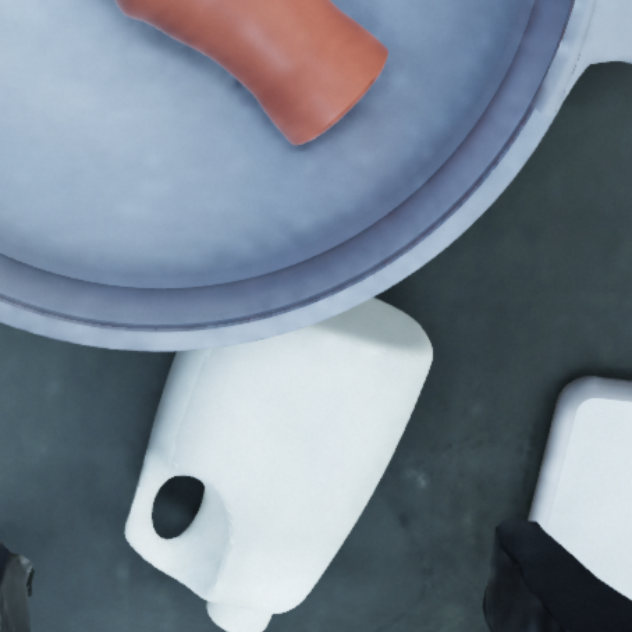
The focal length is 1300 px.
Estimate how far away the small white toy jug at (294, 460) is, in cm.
23.4
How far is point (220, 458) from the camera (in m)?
0.23
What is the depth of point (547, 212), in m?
0.24
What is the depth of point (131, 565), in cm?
26.5
